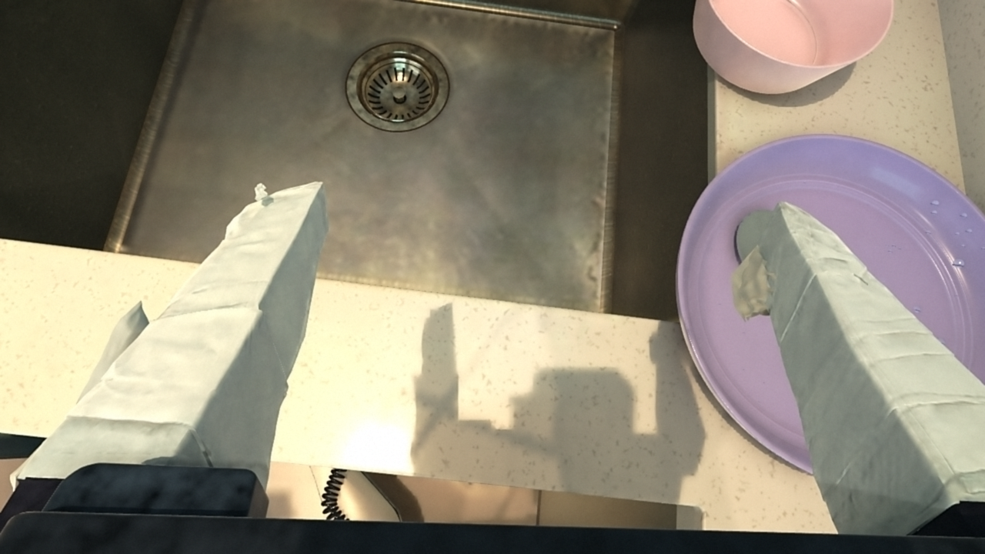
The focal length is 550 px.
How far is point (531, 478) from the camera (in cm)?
29.3
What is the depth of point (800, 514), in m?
0.30
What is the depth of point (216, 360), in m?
0.08
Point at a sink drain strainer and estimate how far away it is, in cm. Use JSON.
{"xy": [394, 98], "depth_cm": 61.2}
